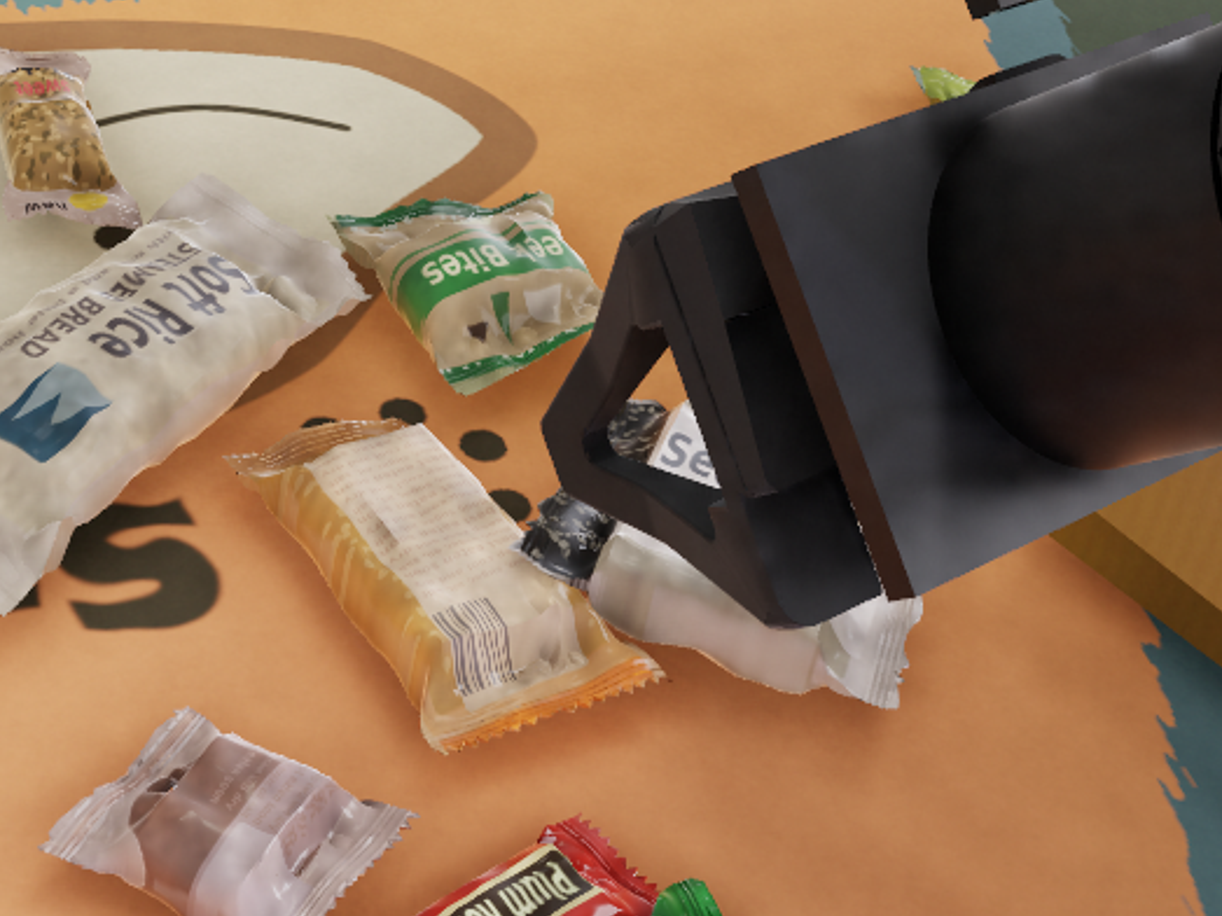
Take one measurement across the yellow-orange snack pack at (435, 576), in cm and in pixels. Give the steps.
Actual size ≈ 3.7 cm
Edge pixels: (360, 630), (513, 521)
Size in the image = √((513 − 360)² + (630 − 521)²) = 188 px
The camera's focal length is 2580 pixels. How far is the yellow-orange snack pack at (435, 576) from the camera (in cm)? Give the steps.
Distance = focal length × actual size ÷ size in the image = 2580 × 3.7 ÷ 188 = 50.8 cm
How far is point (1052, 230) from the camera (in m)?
0.355
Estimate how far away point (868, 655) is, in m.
0.502
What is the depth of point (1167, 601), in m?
0.540
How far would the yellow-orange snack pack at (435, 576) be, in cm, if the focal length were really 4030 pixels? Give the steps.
Distance = focal length × actual size ÷ size in the image = 4030 × 3.7 ÷ 188 = 79.3 cm
